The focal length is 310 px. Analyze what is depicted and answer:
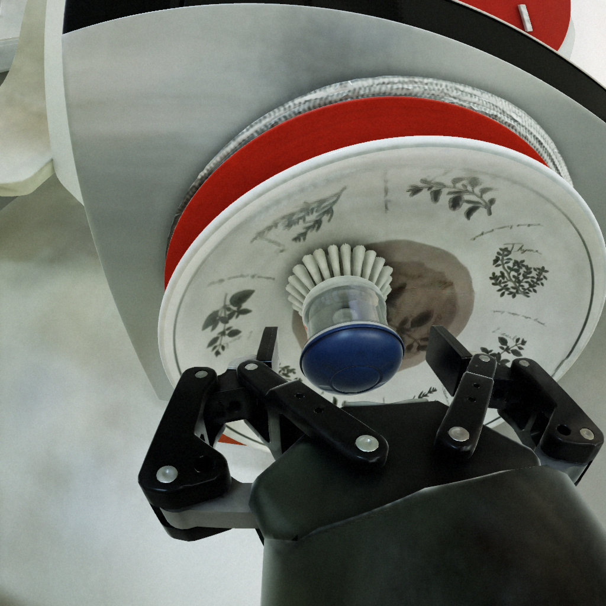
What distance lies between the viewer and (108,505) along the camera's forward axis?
294 mm

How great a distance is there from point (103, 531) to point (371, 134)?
1.625 ft

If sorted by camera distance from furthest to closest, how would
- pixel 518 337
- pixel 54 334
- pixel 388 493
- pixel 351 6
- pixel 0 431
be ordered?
pixel 54 334
pixel 0 431
pixel 518 337
pixel 351 6
pixel 388 493

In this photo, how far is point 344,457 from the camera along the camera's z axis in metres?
0.069

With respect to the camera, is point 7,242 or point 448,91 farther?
point 7,242

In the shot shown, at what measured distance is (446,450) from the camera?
68 mm

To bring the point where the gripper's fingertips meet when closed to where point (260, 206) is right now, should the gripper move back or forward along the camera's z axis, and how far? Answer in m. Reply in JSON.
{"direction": "back", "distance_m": 0.043}

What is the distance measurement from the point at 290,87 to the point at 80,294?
0.610 meters

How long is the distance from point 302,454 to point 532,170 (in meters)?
0.139

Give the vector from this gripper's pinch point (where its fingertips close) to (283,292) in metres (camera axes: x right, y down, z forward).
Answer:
(-0.042, -0.025, 0.053)

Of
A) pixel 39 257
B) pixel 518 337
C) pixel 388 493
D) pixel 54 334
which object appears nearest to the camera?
pixel 388 493

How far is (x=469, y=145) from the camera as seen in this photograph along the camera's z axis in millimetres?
94

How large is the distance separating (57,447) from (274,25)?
1.760 feet

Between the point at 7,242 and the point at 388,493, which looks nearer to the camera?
the point at 388,493

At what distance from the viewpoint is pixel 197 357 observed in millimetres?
216

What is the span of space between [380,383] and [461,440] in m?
0.097

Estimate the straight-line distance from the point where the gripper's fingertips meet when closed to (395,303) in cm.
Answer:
7.9

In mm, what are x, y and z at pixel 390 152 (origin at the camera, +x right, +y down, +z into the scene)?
(33, -56, 105)

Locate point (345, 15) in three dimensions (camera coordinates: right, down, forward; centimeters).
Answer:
(2.3, -15.5, 11.7)

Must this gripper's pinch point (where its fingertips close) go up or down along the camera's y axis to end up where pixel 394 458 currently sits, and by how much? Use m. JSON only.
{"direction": "down", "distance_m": 0.024}

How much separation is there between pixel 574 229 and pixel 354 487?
0.177 metres

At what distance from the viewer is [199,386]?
101mm

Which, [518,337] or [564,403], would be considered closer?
[564,403]

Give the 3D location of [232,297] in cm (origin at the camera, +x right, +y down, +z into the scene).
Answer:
(-4.7, -0.3, 20.8)

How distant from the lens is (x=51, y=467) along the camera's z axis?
0.983 feet

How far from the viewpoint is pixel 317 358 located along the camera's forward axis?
0.154m

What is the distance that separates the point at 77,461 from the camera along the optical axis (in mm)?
321
